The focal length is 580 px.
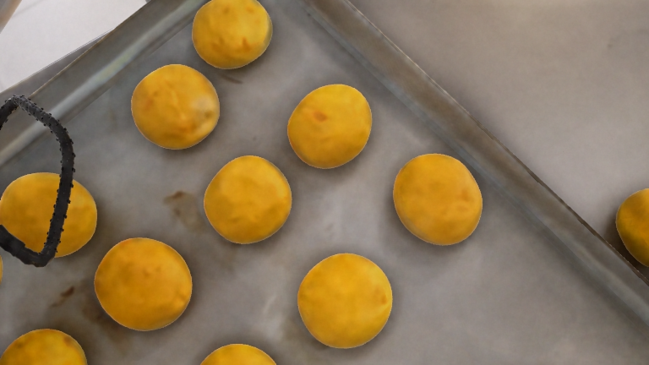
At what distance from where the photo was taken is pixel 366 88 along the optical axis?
0.524m

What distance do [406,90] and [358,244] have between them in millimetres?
143

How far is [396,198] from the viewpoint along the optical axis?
472 millimetres

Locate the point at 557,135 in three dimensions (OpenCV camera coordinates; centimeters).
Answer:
(20.4, -4.1, 51.0)

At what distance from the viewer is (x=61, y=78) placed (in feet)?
1.645

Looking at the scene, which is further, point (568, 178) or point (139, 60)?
point (139, 60)

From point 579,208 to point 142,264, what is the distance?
0.362 m

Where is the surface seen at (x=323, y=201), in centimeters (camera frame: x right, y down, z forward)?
(-0.1, 1.6, 49.8)

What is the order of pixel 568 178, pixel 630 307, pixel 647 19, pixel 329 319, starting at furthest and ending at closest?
pixel 647 19
pixel 568 178
pixel 630 307
pixel 329 319

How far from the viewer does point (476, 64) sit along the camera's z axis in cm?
53.0

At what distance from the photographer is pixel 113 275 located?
45.1cm

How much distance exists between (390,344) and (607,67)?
0.315 m

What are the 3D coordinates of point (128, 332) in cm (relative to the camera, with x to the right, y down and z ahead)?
(-16.0, 12.2, 47.5)

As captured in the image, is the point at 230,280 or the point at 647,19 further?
the point at 647,19

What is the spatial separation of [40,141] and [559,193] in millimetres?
457

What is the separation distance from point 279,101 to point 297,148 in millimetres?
62

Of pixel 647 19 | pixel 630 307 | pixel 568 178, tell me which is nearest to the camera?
pixel 630 307

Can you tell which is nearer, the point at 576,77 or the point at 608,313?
the point at 608,313

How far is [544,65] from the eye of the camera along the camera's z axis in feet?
1.731

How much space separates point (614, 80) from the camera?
20.55 inches

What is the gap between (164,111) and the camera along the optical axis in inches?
18.94

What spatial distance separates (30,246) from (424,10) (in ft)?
1.306

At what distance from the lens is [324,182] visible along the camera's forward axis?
0.502 metres
